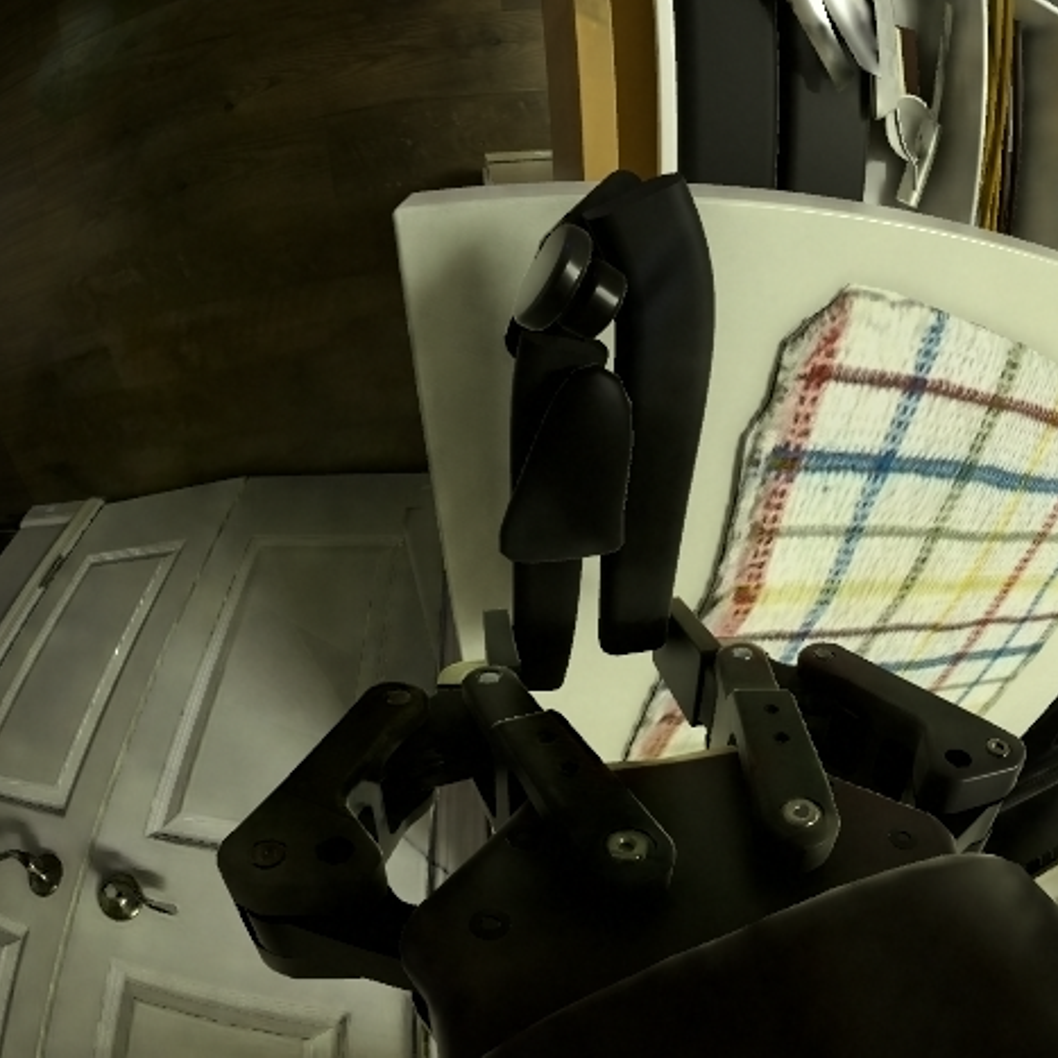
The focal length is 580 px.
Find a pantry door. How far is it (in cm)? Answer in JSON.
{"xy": [62, 741], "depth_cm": 69.7}
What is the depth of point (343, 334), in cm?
106.1
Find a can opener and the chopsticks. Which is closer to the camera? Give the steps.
Can opener: pixel (635, 472), depth ≈ 11.5 cm
Chopsticks: pixel (995, 159), depth ≈ 19.3 cm
Depths: 11.5 < 19.3
Answer: can opener
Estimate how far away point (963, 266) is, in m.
0.12
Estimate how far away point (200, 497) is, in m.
1.20
